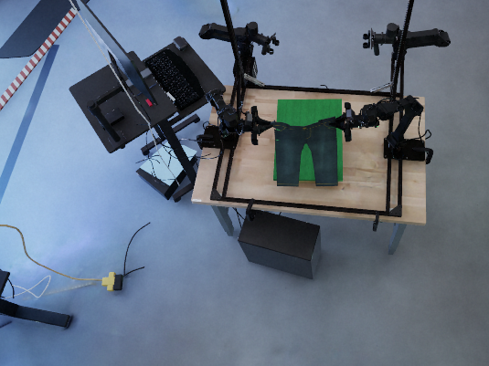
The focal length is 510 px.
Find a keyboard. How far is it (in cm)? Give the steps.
Position in the image: (169, 78)
Opposite edges: (162, 87), (189, 68)
Size in pixels = √((189 - 162)² + (87 - 68)²) = 33 px
Real size ≈ 19.7 cm
Distance from the camera = focal length × real size / size in pixels = 510 × 19.7 / 33 = 304.5 cm
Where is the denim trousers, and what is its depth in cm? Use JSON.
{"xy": [284, 150], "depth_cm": 249.0}
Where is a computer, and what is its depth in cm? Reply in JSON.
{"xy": [292, 249], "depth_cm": 294.9}
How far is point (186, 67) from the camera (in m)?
3.081
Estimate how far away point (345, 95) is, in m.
2.962
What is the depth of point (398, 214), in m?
2.574
